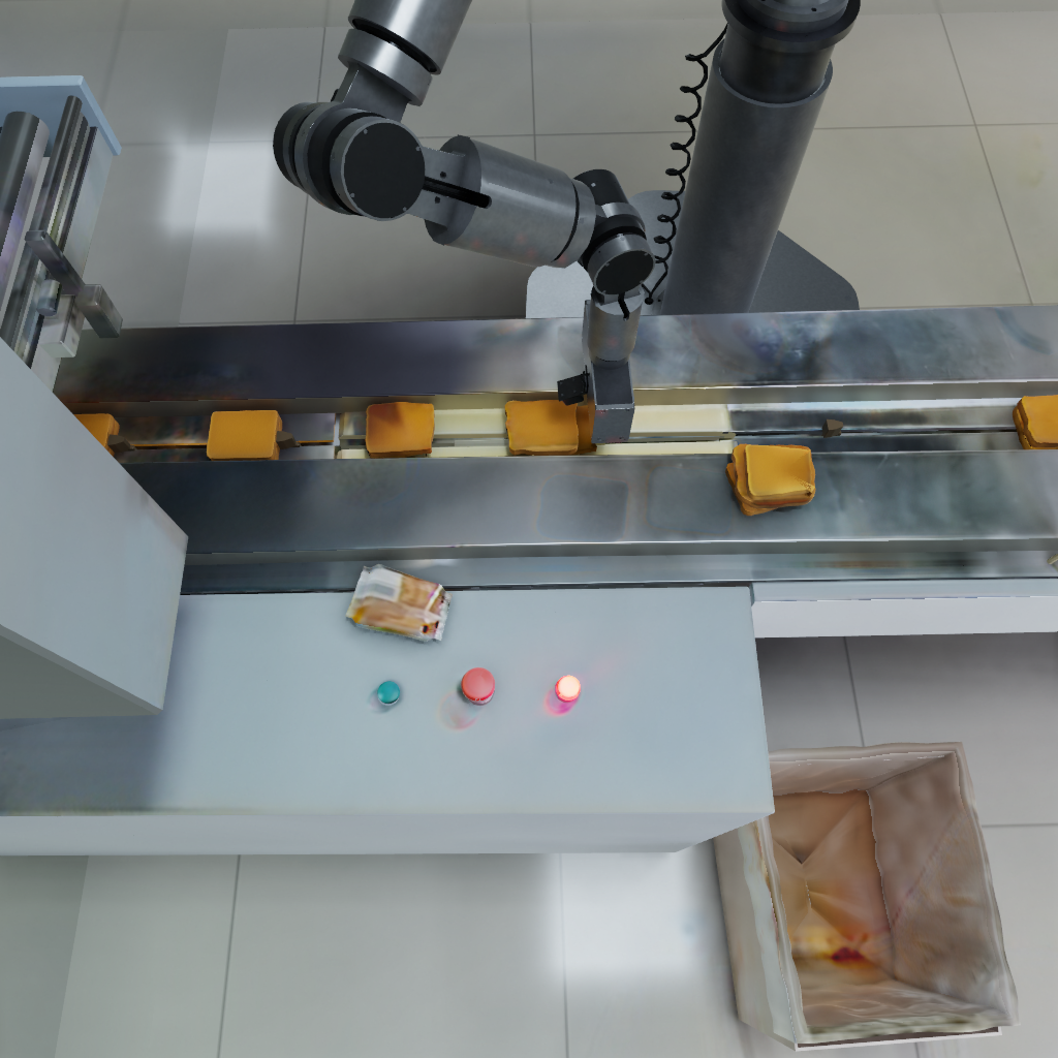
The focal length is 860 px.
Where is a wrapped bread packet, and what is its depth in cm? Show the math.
Location: (391, 610)
Opposite edges: (355, 590), (445, 620)
Apparent span = sqrt((445 - 355)^2 + (620 - 590)^2) = 95 px
Physical span: about 11.2 cm
Distance from the camera = focal length * physical span / apparent span = 860 * 11.2 / 95 = 101.4 cm
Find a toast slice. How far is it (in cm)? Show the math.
Location: (391, 426)
Opposite edges: (365, 429), (434, 429)
Apparent span = 434 - 365 = 69 px
Physical span: about 8.7 cm
Distance from the camera = focal length * physical span / apparent span = 860 * 8.7 / 69 = 108.4 cm
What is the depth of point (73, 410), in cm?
111.5
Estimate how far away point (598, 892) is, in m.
1.603
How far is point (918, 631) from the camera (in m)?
1.144
